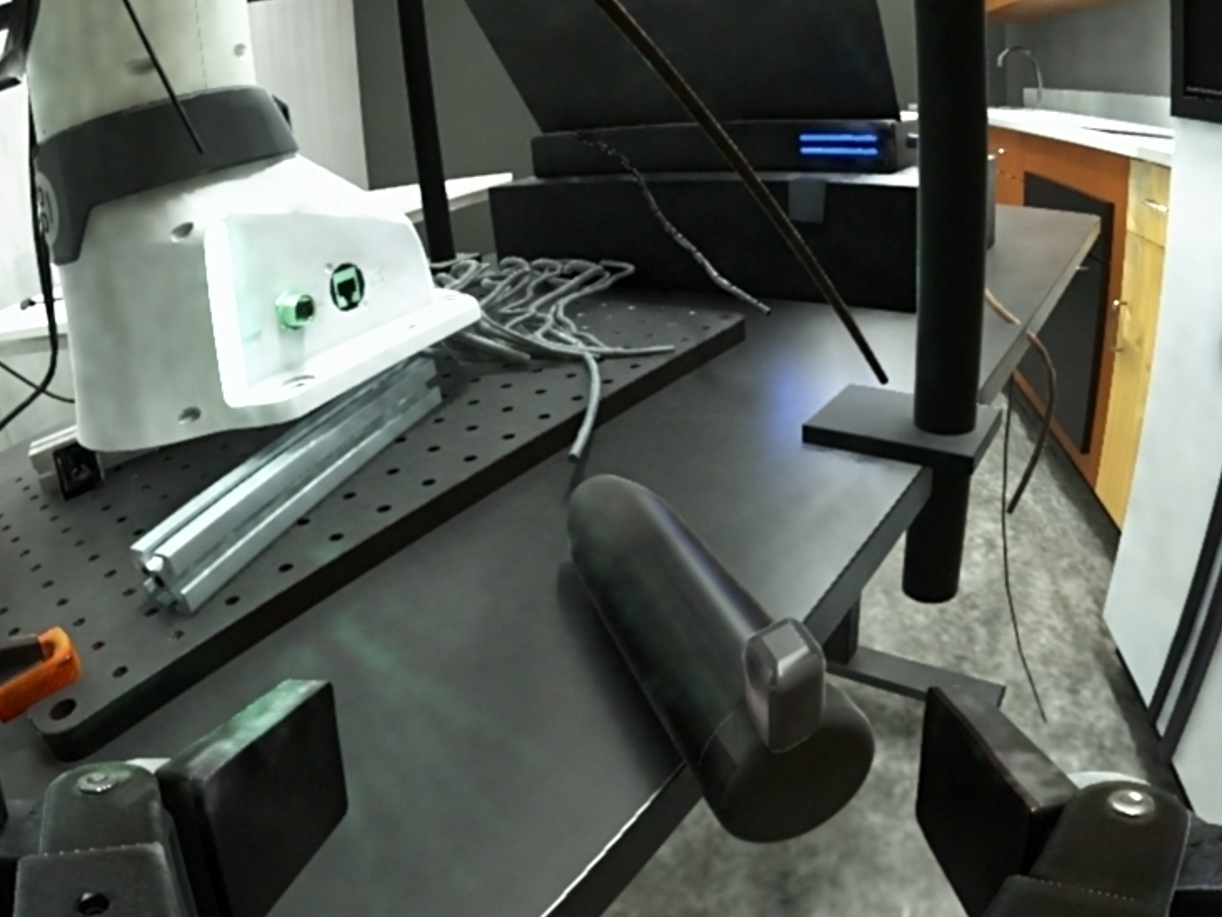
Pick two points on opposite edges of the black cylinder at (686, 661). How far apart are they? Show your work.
Actual span ≈ 3.7 cm
Edge pixels: (643, 688), (768, 613)
Span in the image = √((768 - 643)² + (688 - 613)²) = 146 px
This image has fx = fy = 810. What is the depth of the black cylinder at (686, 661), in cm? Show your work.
Distance = focal length × actual span / span in the image = 810 × 3.7 / 146 = 20.5 cm
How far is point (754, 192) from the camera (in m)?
0.229
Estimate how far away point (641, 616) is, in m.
0.210
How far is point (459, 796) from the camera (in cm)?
19.8
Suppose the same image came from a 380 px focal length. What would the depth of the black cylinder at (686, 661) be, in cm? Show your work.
Distance = focal length × actual span / span in the image = 380 × 3.7 / 146 = 9.6 cm
